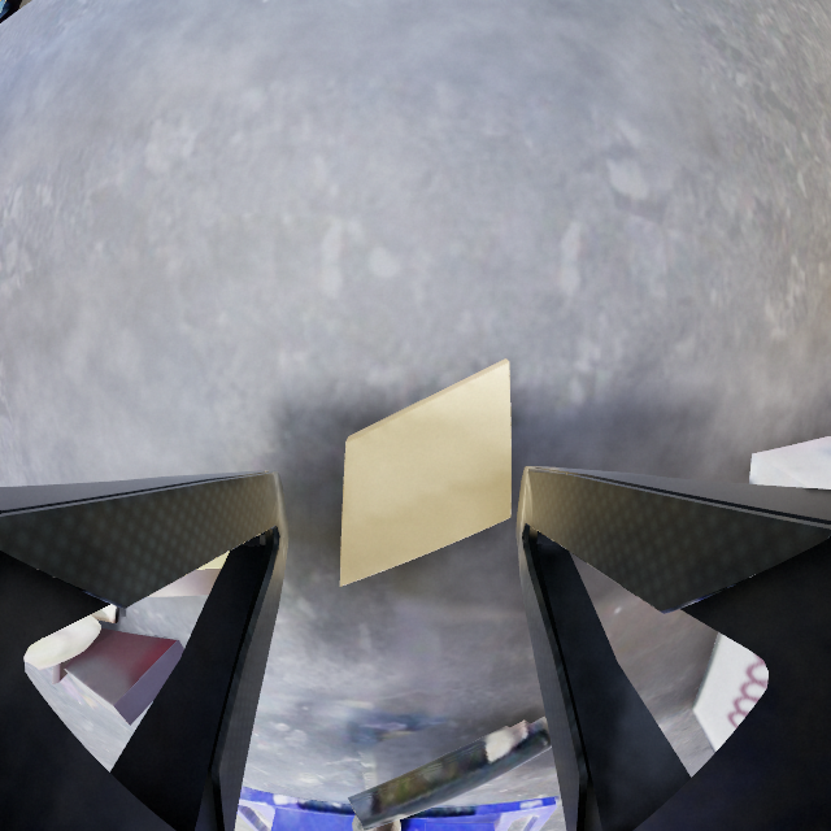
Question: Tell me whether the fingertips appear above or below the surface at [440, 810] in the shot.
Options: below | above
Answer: above

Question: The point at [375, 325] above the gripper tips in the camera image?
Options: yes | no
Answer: yes

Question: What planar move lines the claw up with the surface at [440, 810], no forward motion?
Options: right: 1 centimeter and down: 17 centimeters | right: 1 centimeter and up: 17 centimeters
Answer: right: 1 centimeter and down: 17 centimeters

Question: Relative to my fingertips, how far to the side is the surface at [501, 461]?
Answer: Right: 2 centimeters.

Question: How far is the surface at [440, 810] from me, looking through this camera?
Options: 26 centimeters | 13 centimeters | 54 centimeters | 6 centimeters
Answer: 13 centimeters

